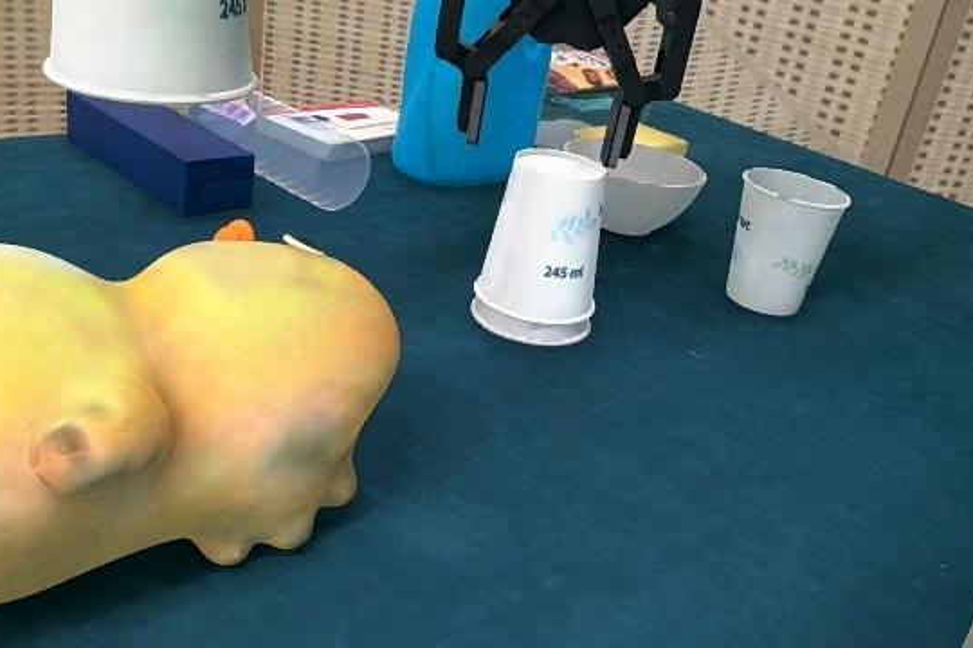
- How long is the white paper cup near (530, 225)? No need to be exact. Don't use digits.
- eleven centimetres
- How wide is the white paper cup near (530, 225), for grasping purposes? No need to be exact. Don't use digits.
- six centimetres
- Where along the depth axis is the yellow toy, counting from the camera? No need to be exact. Don't use digits.
- thirty-two centimetres
- Tell which is farther away: the white paper cup near (530, 225) or the dark blue box near (137, 148).
- the dark blue box
- Estimate the true distance between the yellow toy near (238, 335) and the dark blue box near (137, 148). No need to be exact. Don't use digits.
- forty centimetres
